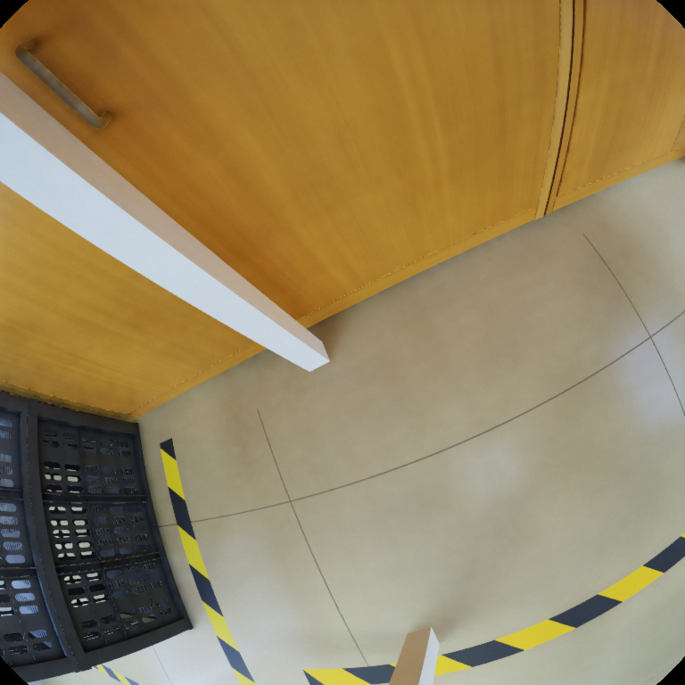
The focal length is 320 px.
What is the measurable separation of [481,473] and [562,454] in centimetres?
12.4

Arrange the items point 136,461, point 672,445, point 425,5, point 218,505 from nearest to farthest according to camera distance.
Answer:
point 425,5
point 672,445
point 218,505
point 136,461

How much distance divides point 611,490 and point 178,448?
771mm

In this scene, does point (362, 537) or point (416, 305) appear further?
point (416, 305)

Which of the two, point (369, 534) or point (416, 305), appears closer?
point (369, 534)

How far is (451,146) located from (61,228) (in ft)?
1.385

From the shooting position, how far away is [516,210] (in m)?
0.438

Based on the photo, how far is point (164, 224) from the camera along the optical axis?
21.8cm

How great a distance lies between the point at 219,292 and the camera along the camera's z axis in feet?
0.936

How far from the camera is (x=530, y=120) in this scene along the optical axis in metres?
0.279

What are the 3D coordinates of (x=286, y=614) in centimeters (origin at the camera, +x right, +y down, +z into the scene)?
(-9.5, 46.2, 40.2)

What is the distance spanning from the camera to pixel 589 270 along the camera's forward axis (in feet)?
1.366

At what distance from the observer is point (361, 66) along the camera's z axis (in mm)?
197

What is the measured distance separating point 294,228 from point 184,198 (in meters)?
0.131

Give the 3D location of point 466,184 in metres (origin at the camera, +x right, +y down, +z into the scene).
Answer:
(0.162, -0.206, 0.360)

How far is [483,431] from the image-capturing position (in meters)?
0.410

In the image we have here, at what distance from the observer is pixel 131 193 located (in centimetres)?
18.5
